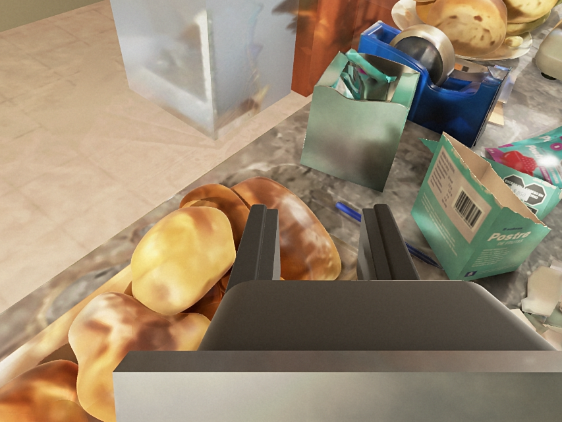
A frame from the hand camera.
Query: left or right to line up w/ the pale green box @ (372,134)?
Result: Right.
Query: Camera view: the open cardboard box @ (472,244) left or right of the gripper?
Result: Right.
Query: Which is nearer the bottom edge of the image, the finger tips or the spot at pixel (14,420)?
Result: The spot at pixel (14,420).
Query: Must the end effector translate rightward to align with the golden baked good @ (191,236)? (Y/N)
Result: N.
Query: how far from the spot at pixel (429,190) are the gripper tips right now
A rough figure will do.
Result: 38 cm.
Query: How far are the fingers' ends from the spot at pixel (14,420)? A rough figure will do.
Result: 29 cm.
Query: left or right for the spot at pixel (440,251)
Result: Right.
